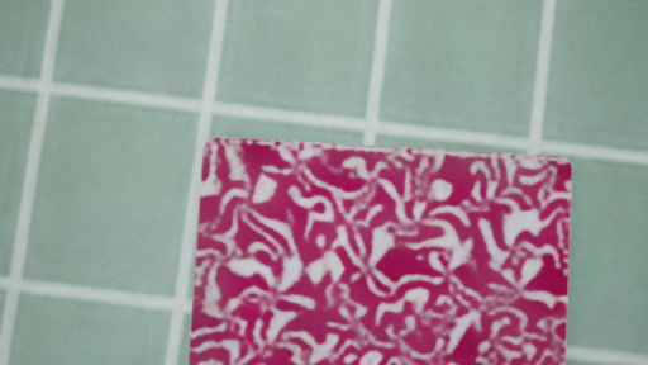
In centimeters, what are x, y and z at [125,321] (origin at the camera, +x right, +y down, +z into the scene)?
(-4.6, 3.2, 54.7)

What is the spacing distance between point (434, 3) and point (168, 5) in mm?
63

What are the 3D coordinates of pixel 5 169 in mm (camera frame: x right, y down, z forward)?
(-74, -3, 555)

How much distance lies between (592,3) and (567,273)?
0.066 meters

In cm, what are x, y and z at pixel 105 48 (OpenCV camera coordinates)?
(-5.2, -3.2, 56.1)

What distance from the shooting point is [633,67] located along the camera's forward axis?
1.838 ft

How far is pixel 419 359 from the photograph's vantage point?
0.543m

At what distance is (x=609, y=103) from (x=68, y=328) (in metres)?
0.137

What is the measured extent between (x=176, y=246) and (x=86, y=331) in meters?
0.029

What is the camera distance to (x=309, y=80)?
560 mm

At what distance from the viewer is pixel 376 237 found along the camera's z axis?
550 millimetres

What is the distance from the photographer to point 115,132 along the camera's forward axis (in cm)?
55.7

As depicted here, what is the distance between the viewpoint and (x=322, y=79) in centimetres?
56.0

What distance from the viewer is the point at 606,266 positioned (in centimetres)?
55.0

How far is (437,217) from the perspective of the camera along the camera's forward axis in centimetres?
55.1

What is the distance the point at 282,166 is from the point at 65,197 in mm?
51

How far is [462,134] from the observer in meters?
0.556
